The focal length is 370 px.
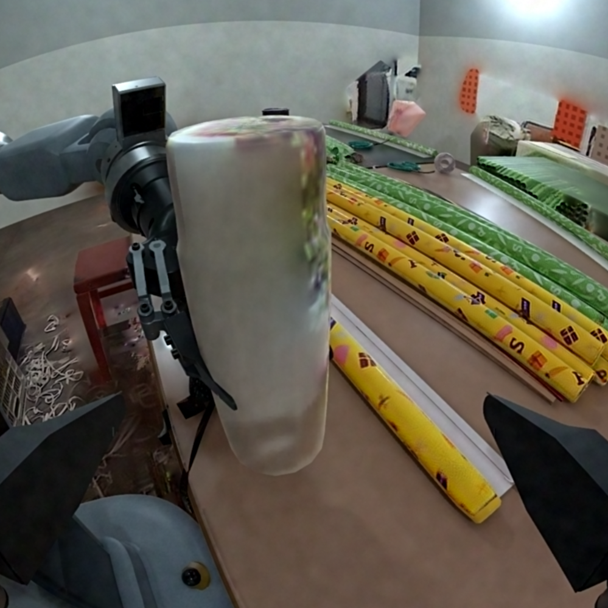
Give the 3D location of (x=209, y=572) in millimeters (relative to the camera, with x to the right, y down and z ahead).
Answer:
(-194, 541, 585)

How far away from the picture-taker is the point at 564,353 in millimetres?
334

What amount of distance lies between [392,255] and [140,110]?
1.222ft

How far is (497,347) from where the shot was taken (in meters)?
0.380

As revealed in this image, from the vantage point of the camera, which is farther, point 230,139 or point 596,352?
point 596,352

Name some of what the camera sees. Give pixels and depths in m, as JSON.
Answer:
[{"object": "white flask", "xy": [279, 227], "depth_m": 0.122}, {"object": "yellow tube", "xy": [551, 319], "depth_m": 0.351}, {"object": "brown strip", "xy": [371, 267], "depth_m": 0.515}, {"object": "white strip", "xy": [459, 424], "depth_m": 0.298}, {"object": "yellow paper roll", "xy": [445, 463], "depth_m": 0.246}]

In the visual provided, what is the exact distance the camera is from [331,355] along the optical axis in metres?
0.197

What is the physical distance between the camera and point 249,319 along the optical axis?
13.7 cm

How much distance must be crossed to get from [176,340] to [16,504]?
13.6 centimetres

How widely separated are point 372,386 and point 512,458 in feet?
0.806

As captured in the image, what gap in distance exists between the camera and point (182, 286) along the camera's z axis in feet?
0.722

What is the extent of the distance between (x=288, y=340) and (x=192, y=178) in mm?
73

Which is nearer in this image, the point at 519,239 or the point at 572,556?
the point at 572,556

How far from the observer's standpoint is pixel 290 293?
136mm

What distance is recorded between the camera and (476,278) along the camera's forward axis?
431 mm

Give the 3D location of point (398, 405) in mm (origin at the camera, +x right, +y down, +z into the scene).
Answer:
(80, 85, 294)

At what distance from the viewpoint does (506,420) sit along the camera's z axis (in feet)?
0.259

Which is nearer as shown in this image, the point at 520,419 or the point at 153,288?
the point at 520,419
